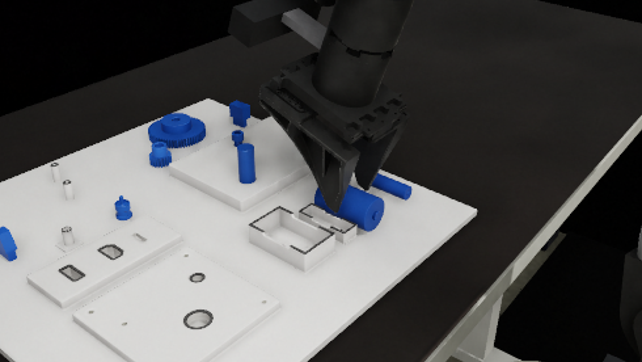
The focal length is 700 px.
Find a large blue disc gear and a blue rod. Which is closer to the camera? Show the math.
Large blue disc gear: pixel (172, 125), depth ≈ 76.0 cm
Blue rod: pixel (249, 165), depth ≈ 66.6 cm
Compare the depths: 66.6 < 76.0
Answer: blue rod
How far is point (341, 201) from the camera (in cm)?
61.7
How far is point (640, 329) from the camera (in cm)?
38.6
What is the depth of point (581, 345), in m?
1.734
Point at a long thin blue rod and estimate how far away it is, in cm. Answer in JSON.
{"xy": [379, 181], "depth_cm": 69.3}
